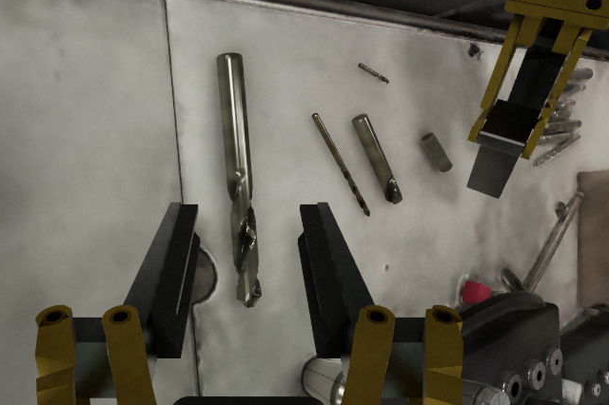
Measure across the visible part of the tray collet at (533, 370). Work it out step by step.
Real span ~ 2.5 cm
Endpoints: (533, 359), (533, 389)
Apparent span = 389 - 359 = 30 px
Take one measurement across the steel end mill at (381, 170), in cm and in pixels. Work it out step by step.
Real span ~ 7.1 cm
Endpoints: (357, 115), (397, 204)
Apparent span = sqrt((397 - 357)**2 + (204 - 115)**2) = 98 px
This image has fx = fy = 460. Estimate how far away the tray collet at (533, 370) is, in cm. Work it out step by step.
Depth = focal length * real span / apparent span = 460 * 2.5 / 30 = 38.3 cm
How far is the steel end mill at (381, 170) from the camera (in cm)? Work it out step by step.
Depth = focal length * real span / apparent span = 460 * 7.1 / 98 = 33.3 cm
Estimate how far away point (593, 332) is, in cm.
51.6
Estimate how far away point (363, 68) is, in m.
0.317
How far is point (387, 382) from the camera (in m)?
0.132
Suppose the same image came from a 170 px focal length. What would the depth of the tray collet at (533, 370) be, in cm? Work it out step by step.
Depth = focal length * real span / apparent span = 170 * 2.5 / 30 = 14.2 cm
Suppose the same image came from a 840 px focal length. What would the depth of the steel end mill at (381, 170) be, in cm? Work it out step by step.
Depth = focal length * real span / apparent span = 840 * 7.1 / 98 = 60.9 cm
